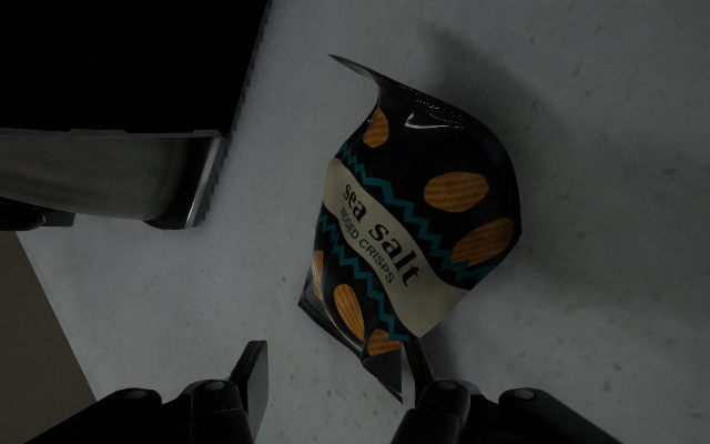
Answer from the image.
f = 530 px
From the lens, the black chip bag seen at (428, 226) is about 21.9 centimeters away.
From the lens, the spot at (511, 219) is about 19.6 centimeters away.
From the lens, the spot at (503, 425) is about 13.0 centimeters away.
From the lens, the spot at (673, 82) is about 19.6 centimeters away.
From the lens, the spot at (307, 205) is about 34.3 centimeters away.
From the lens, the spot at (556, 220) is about 22.6 centimeters away.
